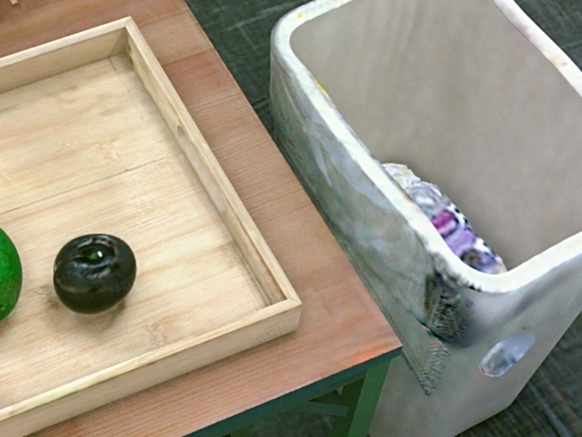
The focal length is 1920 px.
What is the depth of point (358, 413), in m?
1.462
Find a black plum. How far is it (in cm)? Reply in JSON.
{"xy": [91, 274], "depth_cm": 133.3}
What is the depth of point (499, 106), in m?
1.767
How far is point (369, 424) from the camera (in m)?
1.490
